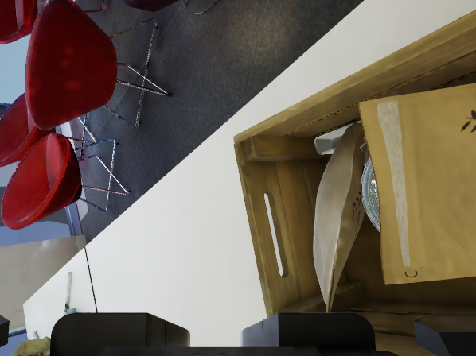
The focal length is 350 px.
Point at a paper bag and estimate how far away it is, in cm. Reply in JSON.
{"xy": [344, 226], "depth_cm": 28.3}
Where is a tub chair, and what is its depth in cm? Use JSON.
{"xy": [85, 71], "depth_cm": 180.7}
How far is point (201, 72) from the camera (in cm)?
185.0
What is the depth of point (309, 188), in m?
0.422
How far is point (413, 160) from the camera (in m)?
0.236
